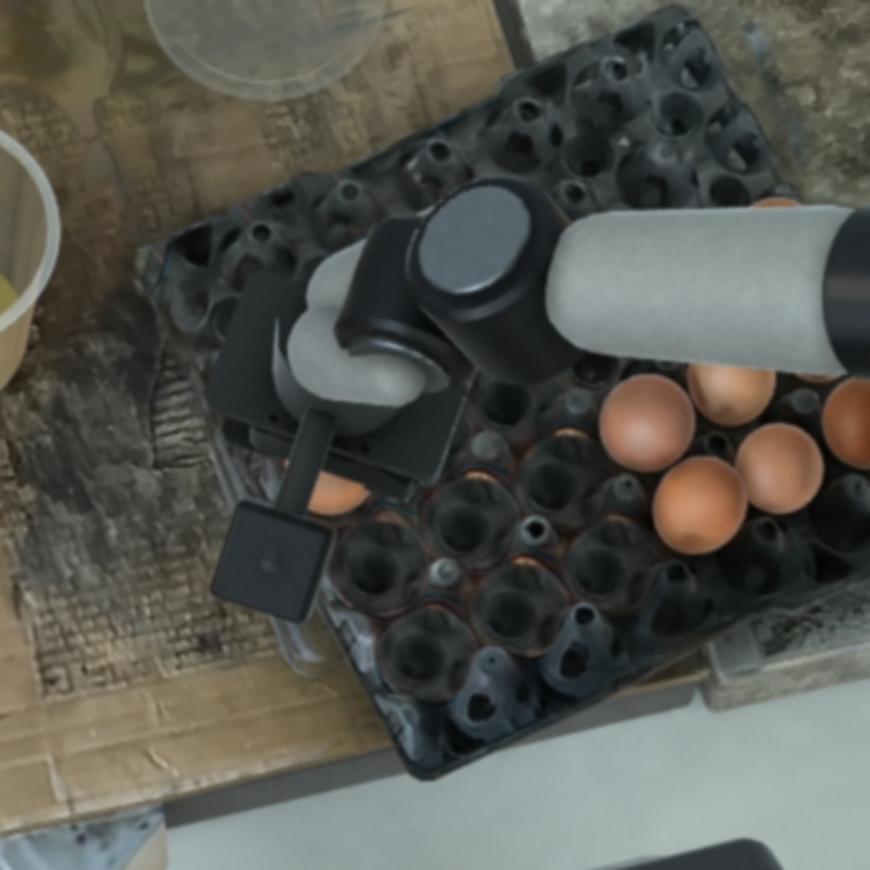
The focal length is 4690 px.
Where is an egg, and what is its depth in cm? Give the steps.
Pixel: (699, 520)
Edges: (699, 457), (699, 553)
Apparent size = 553 - 457 = 96 px
Real size ~ 4.3 cm
Distance from the camera = focal length * real size / apparent size = 4690 * 4.3 / 96 = 210.1 cm
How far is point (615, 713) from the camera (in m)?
2.10
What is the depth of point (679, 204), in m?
2.10
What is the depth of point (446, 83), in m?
2.17
